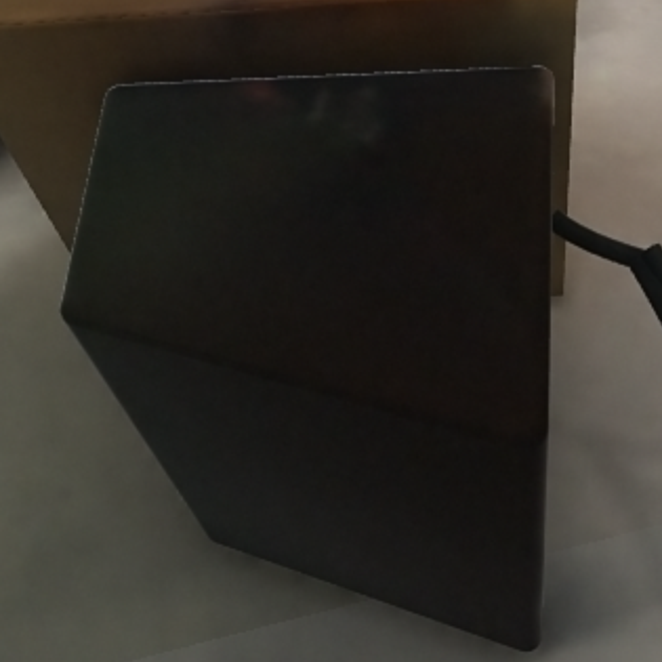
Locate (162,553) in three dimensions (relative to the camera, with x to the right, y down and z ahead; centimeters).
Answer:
(-5.5, 7.6, 28.0)

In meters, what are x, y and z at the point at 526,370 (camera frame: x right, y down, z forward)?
(0.040, 0.008, 0.154)

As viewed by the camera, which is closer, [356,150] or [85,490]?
[356,150]

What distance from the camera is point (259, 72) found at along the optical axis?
10.27 inches

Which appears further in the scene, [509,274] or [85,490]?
[85,490]

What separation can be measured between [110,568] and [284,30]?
0.613 ft

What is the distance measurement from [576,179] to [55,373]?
0.826 feet

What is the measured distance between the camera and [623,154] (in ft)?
1.237

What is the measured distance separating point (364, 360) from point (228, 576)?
0.442 feet

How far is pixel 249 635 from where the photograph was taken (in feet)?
0.833

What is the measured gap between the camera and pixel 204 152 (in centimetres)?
22.7

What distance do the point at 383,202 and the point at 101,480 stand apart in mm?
169

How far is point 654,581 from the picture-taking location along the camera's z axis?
23.5cm

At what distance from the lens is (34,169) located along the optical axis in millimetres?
305

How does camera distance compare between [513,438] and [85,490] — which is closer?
[513,438]

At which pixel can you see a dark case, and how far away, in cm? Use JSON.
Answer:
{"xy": [354, 352], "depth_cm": 16.7}

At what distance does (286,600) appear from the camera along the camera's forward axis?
25.9cm

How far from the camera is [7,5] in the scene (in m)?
0.270
